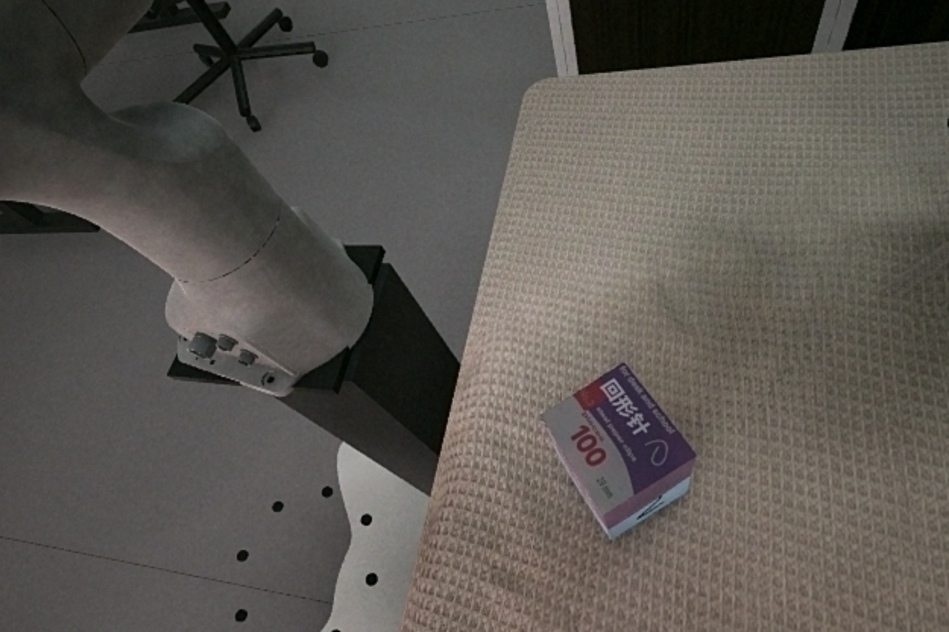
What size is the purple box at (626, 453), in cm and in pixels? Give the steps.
Physical size ≈ 8.1 cm
Edges: (584, 387), (655, 499)
Size in pixels = √((655 - 584)² + (499 - 387)²) = 133 px
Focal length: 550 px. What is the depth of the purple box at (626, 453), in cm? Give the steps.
Distance from the camera = focal length · physical size / size in pixels = 550 · 8.1 / 133 = 33.5 cm
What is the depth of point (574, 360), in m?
0.485
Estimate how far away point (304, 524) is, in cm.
126.1
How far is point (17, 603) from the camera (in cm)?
134.5
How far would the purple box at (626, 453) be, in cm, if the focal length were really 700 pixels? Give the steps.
Distance from the camera = focal length · physical size / size in pixels = 700 · 8.1 / 133 = 42.6 cm
